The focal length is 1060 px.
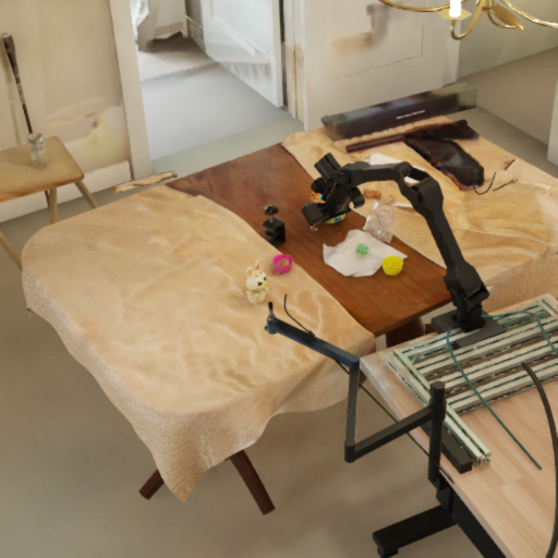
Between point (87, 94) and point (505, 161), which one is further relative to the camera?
point (87, 94)

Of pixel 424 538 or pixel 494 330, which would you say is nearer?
pixel 494 330

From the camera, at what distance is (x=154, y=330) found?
9.179ft

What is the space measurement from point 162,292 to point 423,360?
2.441 ft

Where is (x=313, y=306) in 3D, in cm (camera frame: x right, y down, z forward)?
(9.2, 7.5, 285.0)

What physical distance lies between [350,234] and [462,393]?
0.71m

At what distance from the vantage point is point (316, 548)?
313.0 cm

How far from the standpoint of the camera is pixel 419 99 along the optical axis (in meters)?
3.64

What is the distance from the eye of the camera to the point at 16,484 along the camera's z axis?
3388 mm

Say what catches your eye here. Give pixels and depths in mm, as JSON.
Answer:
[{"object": "bunny toy", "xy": [258, 286], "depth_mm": 2819}, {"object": "clear cylindrical container", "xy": [37, 153], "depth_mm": 3599}, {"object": "black clamp", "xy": [278, 232], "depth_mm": 3084}, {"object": "clear plastic bag", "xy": [378, 226], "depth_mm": 3108}, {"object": "white paper sheet", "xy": [374, 258], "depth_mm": 2999}, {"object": "long black box", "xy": [411, 107], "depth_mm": 3619}]

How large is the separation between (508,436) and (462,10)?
1.02 m

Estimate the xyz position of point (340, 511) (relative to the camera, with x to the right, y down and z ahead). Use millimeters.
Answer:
(188, 712, 3241)

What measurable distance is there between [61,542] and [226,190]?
3.916 ft

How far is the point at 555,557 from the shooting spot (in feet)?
7.25

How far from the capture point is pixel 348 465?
3.39 m

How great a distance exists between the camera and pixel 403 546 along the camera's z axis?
306.7cm

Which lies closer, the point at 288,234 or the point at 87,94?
the point at 288,234

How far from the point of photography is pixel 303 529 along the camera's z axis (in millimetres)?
3192
